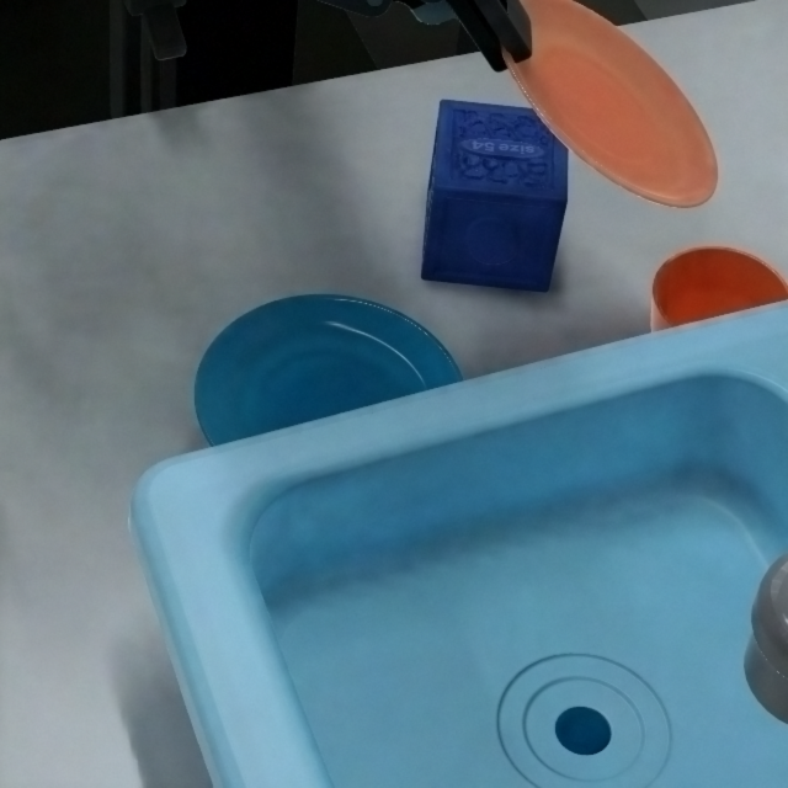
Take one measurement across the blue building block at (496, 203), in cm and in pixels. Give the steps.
Real size ≈ 7.4 cm
Opposite edges: (488, 286), (506, 106)
Apparent size = √((506 - 488)² + (286 - 106)²) = 181 px
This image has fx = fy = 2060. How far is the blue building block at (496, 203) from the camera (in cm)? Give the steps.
Distance from the camera = focal length × real size / apparent size = 2060 × 7.4 / 181 = 84.2 cm
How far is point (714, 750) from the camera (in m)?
0.669
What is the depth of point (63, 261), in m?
0.839
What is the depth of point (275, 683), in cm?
60.3
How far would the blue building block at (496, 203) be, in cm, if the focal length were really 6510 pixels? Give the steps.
Distance from the camera = focal length × real size / apparent size = 6510 × 7.4 / 181 = 266.2 cm
